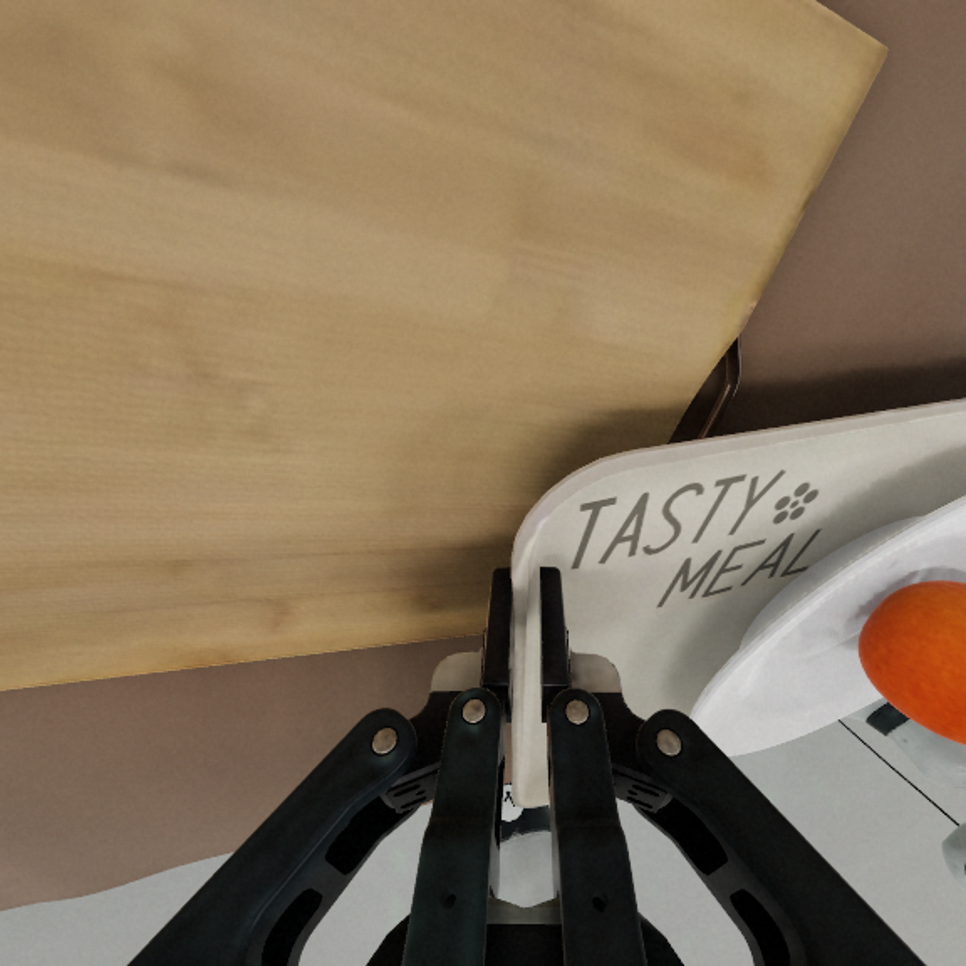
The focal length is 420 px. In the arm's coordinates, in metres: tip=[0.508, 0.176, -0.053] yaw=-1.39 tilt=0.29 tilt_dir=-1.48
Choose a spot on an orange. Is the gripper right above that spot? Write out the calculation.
Orange: at (918, 638)
Where the gripper would land: (498, 507)
Gap right in the picture: about 0.182 m
Gap up in the picture: about -0.069 m
Picture right, in the arm's axes = (cos(yaw), sin(yaw)) = (cos(-1.39), sin(-1.39)) = (0.180, -0.984)
Picture up, in the arm's axes = (-sin(yaw), cos(yaw)) = (0.984, 0.180)
Move = gap right * picture right + gap up * picture up = 0.182 * (0.180, -0.984) + (-0.069) * (0.984, 0.180) = (-0.035, -0.192) m
New position = tip + move = (0.508, 0.176) + (-0.035, -0.192) = (0.473, -0.016) m
Length of the move = sqrt((-0.035)^2 + (-0.192)^2) = 0.195 m
Lined up (within 0.02 m)? 0.195 >= 0.02, so no
